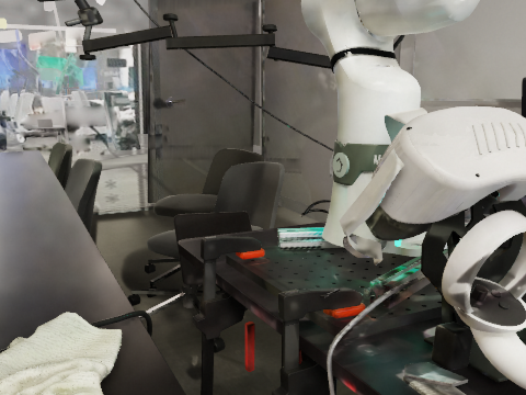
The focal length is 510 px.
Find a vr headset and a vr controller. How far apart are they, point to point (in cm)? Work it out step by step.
Vr headset: at (415, 183), depth ≈ 46.8 cm
Vr controller: at (494, 330), depth ≈ 42.9 cm
Gap across the image ≈ 13.4 cm
Depth gap = 46.8 - 42.9 = 3.9 cm
Total distance = √(gap across the image² + depth gap²) = √(13.4² + 3.9²) = 14.0 cm
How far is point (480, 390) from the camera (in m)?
0.458
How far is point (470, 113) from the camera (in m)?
0.489
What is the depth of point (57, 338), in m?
0.633
